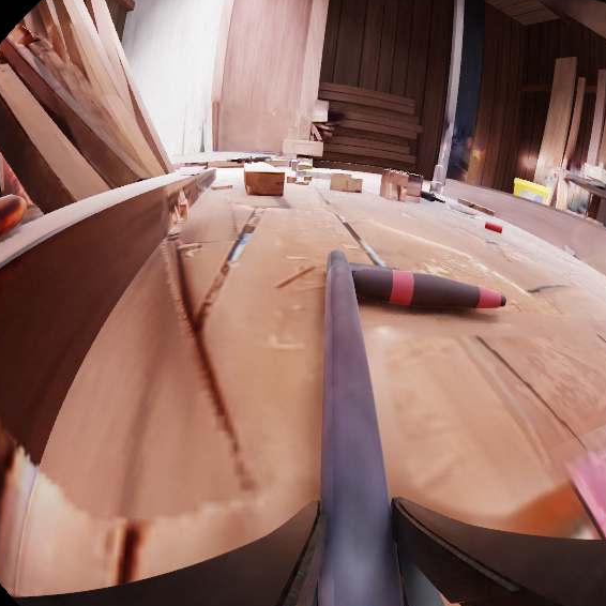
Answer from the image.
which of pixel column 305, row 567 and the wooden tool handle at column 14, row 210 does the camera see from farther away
the wooden tool handle at column 14, row 210

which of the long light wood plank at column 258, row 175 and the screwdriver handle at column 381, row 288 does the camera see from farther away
the long light wood plank

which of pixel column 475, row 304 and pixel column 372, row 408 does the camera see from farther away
pixel column 475, row 304

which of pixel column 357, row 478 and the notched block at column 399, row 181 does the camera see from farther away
the notched block at column 399, row 181

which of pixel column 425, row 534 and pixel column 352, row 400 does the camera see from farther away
pixel column 352, row 400

